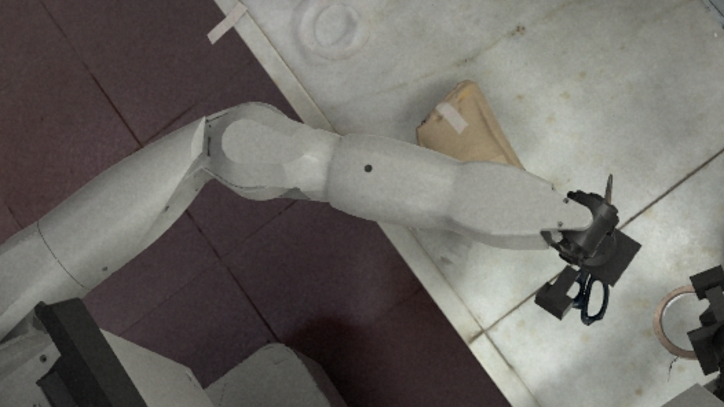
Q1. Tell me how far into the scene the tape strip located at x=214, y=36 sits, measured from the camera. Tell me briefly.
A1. Approximately 275 cm.

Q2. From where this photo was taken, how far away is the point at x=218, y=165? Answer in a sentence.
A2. That's 230 cm.

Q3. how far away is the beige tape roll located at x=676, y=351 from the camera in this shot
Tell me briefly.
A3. Approximately 238 cm.

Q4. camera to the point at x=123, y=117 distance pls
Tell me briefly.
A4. Roughly 375 cm from the viewpoint.

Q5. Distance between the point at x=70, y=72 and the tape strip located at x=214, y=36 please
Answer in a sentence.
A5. I get 112 cm.

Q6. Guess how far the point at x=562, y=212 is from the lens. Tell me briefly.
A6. Somewhere near 218 cm.

